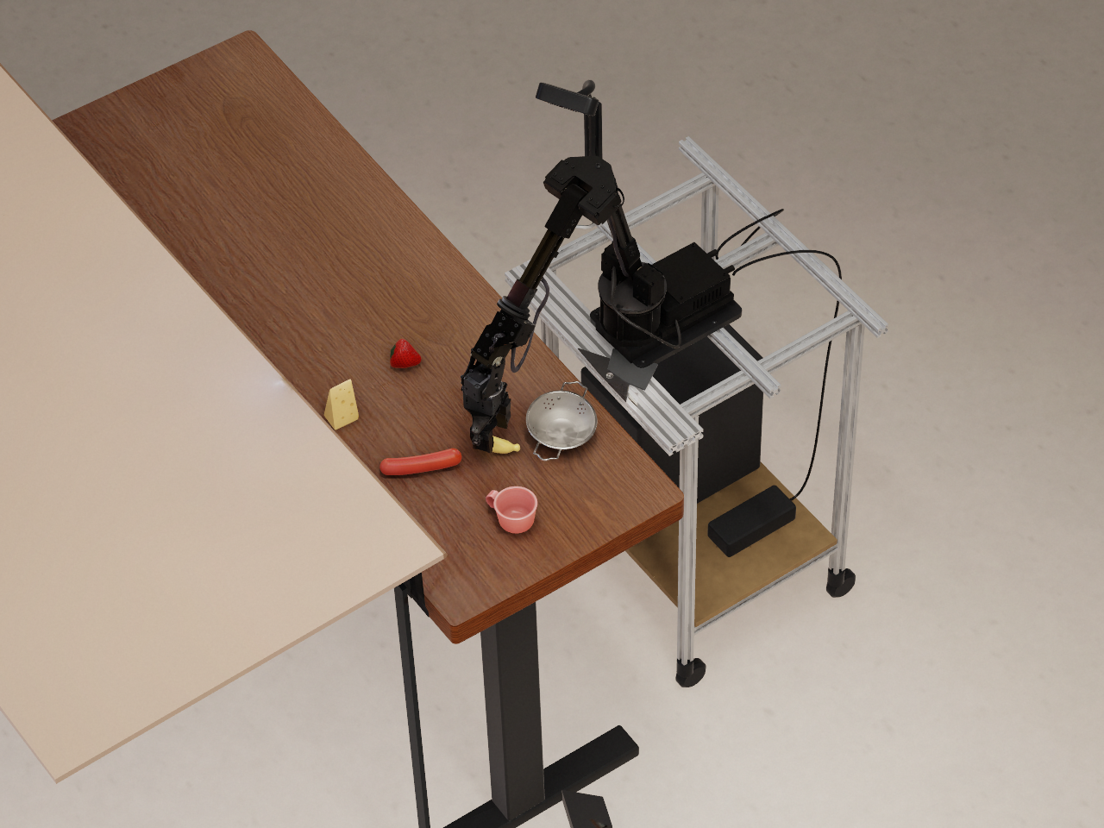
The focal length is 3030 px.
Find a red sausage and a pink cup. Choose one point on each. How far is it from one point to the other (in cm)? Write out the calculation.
Red sausage: at (412, 465), depth ≈ 426.7 cm
Pink cup: at (522, 502), depth ≈ 422.5 cm
Gap across the image ≈ 16.3 cm
Depth gap = 426.7 - 422.5 = 4.2 cm
Total distance = √(gap across the image² + depth gap²) = √(16.3² + 4.2²) = 16.8 cm
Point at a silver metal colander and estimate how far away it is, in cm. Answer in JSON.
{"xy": [561, 417], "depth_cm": 433.7}
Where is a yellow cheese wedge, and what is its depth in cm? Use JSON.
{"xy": [341, 398], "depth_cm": 432.5}
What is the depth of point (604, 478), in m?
4.27
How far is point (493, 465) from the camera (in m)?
4.29
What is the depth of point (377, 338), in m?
4.46
